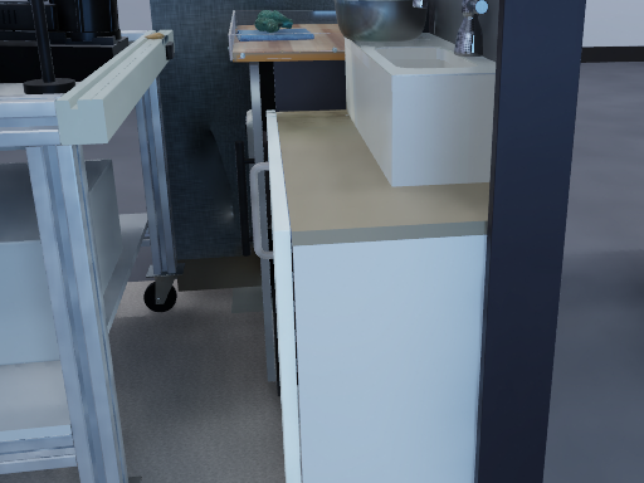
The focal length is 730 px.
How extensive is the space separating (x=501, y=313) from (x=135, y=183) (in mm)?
1816

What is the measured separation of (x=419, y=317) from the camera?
1.934 ft

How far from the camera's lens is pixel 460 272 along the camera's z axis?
57.8 centimetres

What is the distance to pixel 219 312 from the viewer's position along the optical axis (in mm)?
1422

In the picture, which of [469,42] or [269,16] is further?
[269,16]

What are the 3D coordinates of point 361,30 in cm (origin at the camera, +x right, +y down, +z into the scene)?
(4.5, -24.1, 82.8)

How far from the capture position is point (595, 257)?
161.3 cm

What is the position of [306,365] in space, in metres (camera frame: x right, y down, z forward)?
(-0.012, 0.099, 0.596)

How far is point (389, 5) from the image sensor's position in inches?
31.75

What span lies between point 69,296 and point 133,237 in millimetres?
543

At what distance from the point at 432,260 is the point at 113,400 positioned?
0.408 m

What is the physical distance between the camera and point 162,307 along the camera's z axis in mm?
1423

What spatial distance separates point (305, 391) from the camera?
605 millimetres

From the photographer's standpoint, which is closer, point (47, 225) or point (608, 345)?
point (47, 225)

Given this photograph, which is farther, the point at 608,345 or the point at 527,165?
the point at 608,345

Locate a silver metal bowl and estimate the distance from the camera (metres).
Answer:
[385, 13], 0.810 metres

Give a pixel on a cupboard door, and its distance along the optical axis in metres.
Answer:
[288, 355], 0.593 metres

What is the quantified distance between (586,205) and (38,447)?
1.570 meters

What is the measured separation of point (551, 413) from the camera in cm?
107.5
